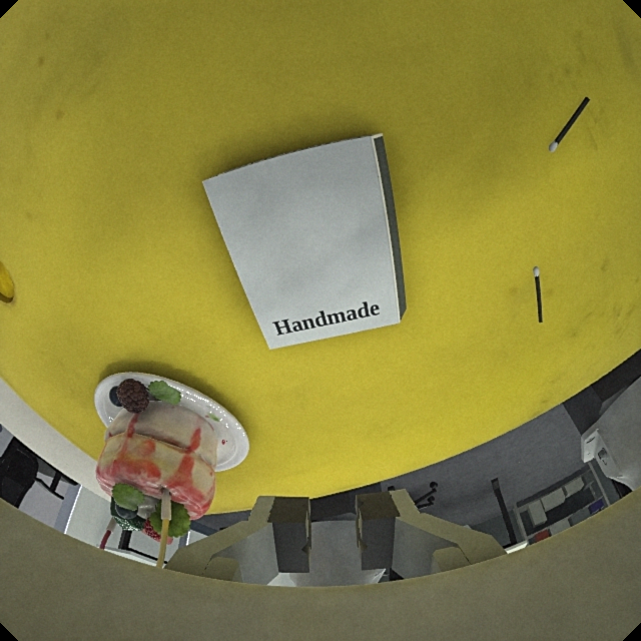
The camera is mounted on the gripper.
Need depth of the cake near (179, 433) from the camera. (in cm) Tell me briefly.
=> Close to 16.3 cm.
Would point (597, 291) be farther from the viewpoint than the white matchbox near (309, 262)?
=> Yep.
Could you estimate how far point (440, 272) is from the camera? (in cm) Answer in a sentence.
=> It's 13.9 cm away.
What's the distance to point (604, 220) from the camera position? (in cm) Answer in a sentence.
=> Its depth is about 11.7 cm.
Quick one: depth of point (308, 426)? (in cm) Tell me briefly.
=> About 20.8 cm.
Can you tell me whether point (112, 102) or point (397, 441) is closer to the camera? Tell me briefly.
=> Going with point (112, 102).
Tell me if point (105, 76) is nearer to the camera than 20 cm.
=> Yep.
